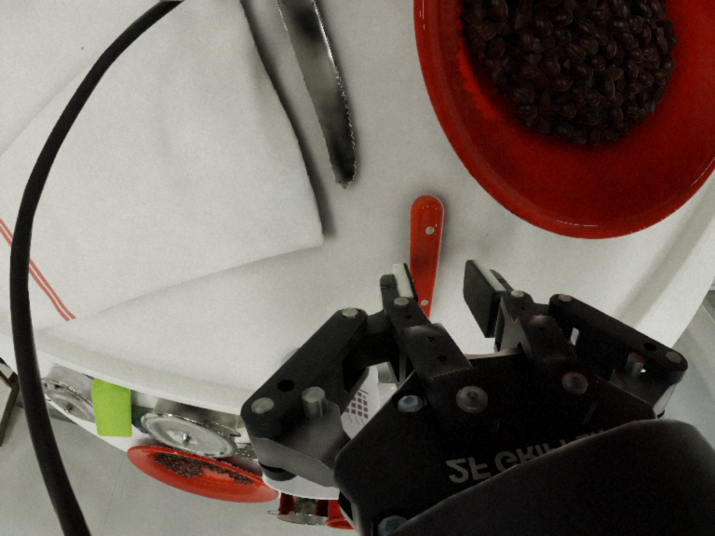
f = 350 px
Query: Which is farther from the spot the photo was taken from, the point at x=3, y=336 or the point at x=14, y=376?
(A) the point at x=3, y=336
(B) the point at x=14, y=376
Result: B
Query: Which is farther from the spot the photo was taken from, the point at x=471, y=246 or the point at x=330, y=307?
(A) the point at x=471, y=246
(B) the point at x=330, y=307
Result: B
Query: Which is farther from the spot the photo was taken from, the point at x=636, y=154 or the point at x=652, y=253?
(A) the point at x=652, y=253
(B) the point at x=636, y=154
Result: A
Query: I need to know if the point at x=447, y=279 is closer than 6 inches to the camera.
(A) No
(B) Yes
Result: A
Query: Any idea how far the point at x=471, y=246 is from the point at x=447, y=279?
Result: 1.1 inches
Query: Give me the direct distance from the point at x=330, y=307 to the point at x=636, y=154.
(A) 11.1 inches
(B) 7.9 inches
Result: B
